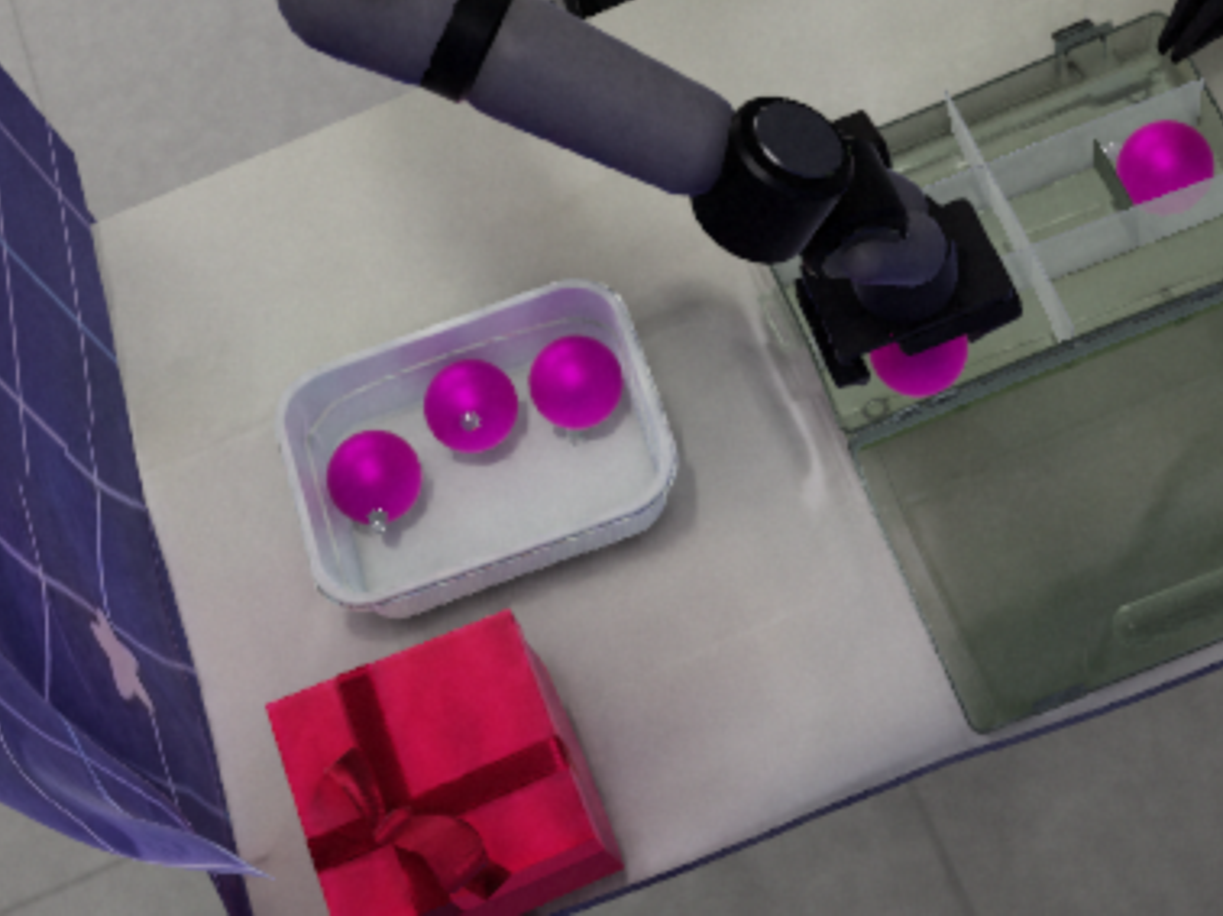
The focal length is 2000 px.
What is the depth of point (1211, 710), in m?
1.847
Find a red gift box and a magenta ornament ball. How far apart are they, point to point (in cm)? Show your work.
Red gift box: pixel (496, 804), depth ≈ 105.7 cm
Magenta ornament ball: pixel (561, 393), depth ≈ 120.3 cm
Difference in the image plane ≈ 21.5 cm
Depth difference = 120.3 − 105.7 = 14.6 cm
Distance = √(difference in the image plane² + depth difference²) = √(21.5² + 14.6²) = 26.0 cm
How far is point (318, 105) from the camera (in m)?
2.336
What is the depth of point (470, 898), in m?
1.047
